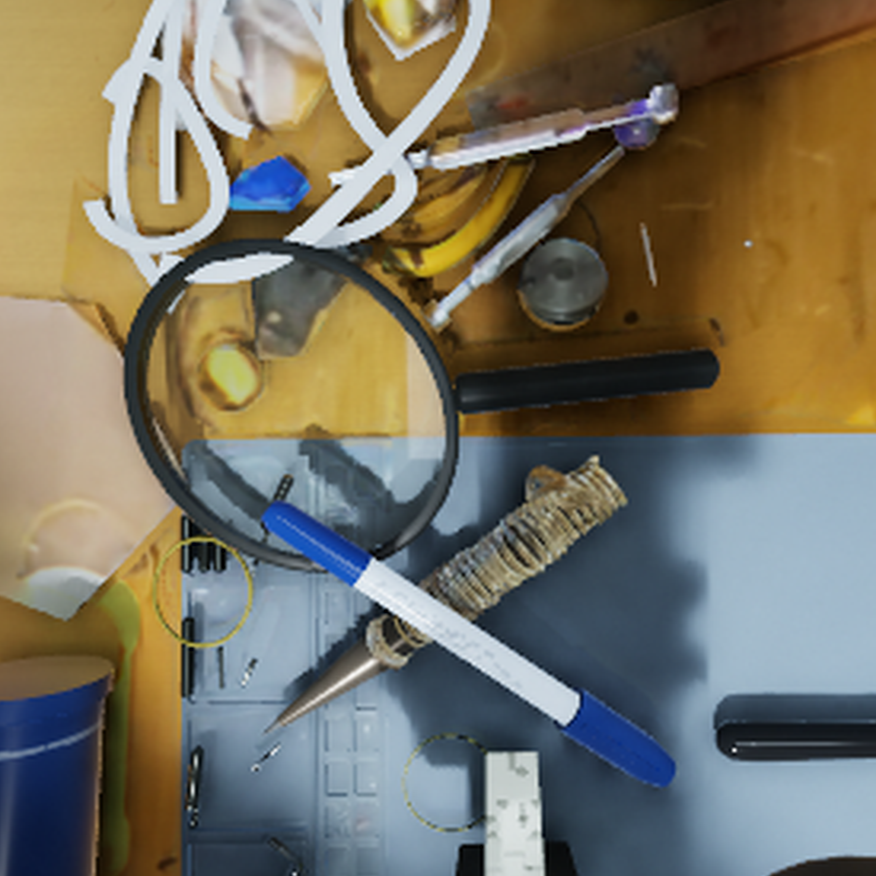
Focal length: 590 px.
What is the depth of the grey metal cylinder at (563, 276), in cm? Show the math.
True span ≈ 2.8 cm
Edges: (563, 239), (563, 330)
Span in the image = 330 - 239 = 91 px
Distance = focal length × true span / span in the image = 590 × 2.8 / 91 = 18.2 cm
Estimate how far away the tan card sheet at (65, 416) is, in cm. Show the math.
True span ≈ 9.6 cm
Edges: (52, 614), (74, 303)
Span in the image = √((74 - 52)² + (614 - 303)²) = 312 px
Distance = focal length × true span / span in the image = 590 × 9.6 / 312 = 18.2 cm
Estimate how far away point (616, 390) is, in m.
0.174
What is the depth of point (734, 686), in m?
0.182
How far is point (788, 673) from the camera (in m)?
0.182
